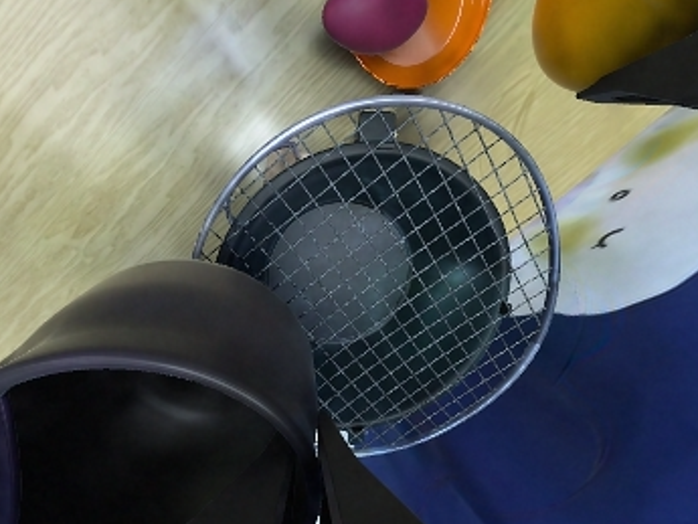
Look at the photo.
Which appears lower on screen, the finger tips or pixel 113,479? pixel 113,479
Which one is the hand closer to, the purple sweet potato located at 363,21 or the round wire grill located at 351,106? round wire grill
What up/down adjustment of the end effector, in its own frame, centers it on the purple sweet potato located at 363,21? up 205 mm
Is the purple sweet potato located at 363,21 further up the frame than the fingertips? yes
